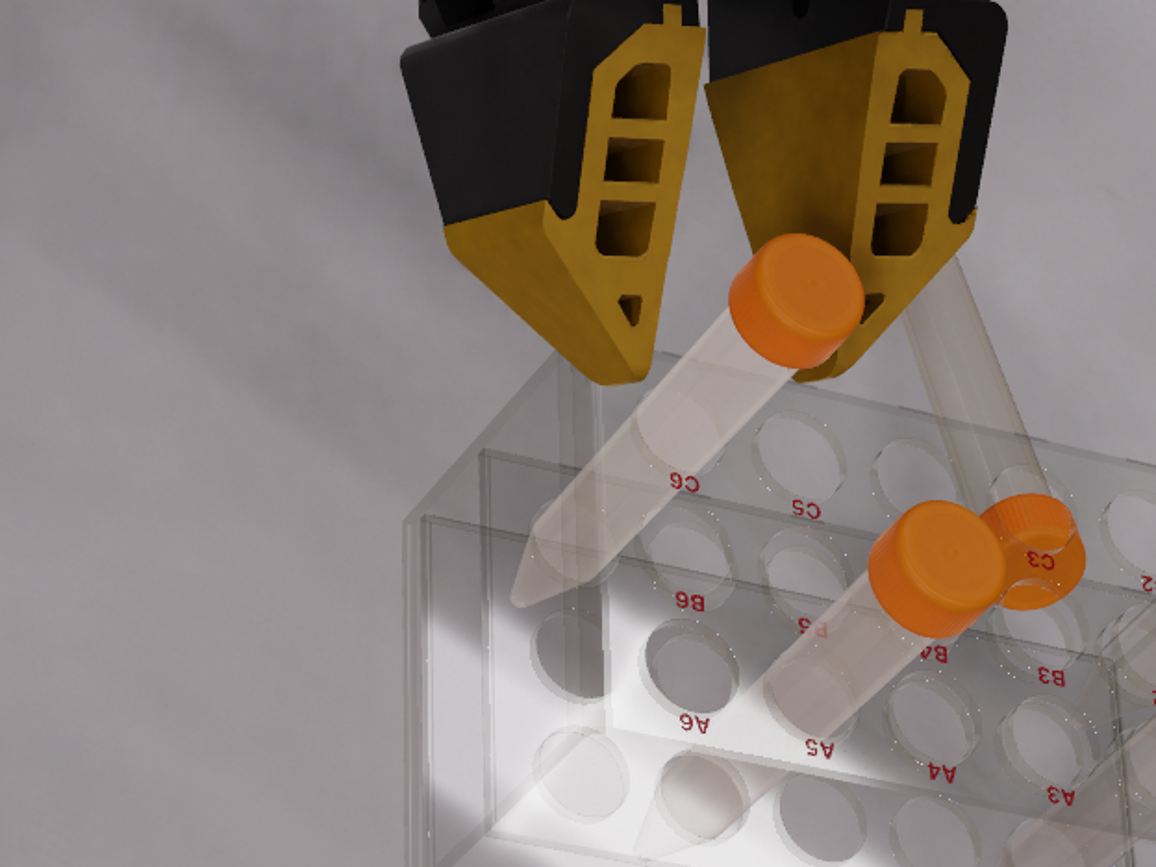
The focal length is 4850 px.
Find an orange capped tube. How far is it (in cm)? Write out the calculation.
Pixel: (680, 414)
Edges: (674, 365), (742, 426)
Size in the image = √((742 − 674)² + (426 − 365)²) = 91 px
Real size ≈ 1.6 cm
Depth = focal length × real size / size in the image = 4850 × 1.6 / 91 = 85.3 cm
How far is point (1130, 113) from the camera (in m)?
1.045
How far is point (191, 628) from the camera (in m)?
0.872
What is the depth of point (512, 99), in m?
0.810
